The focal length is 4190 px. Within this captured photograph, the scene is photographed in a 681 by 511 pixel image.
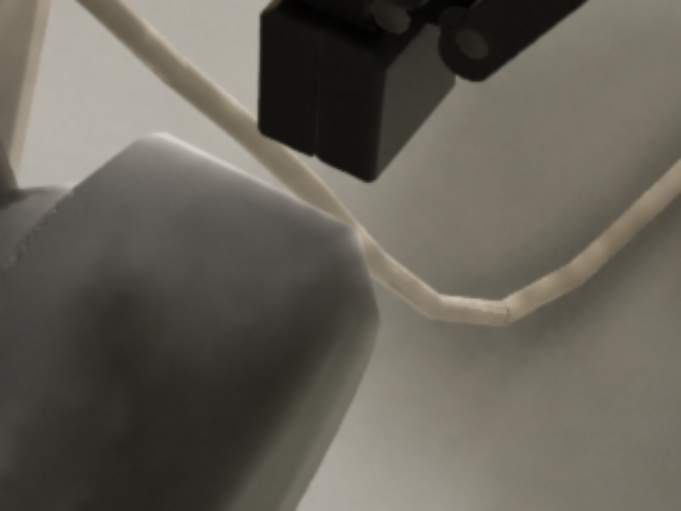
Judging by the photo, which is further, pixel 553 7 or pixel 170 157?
pixel 170 157

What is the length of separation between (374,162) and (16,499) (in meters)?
0.05

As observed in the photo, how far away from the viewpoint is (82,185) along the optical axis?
468 millimetres

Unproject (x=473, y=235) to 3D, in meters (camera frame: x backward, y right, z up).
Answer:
(-0.730, 0.023, 0.004)

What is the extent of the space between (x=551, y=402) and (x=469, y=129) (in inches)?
2.19

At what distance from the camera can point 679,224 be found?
0.74 m

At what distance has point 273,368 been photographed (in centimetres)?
46.1

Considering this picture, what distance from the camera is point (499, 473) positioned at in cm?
70.6

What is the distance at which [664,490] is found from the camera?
71.0 centimetres

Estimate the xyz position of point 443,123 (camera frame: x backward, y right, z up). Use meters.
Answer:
(-0.741, 0.018, 0.023)

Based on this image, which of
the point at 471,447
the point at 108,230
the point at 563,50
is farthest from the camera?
the point at 563,50

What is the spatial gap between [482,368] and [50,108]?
8.8 cm

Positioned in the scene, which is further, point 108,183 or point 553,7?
point 108,183

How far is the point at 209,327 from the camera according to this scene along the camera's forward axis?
1.500 ft

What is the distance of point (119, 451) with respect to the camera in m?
0.45

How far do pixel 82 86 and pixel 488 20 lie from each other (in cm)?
31.8

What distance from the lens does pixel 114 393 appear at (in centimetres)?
45.3
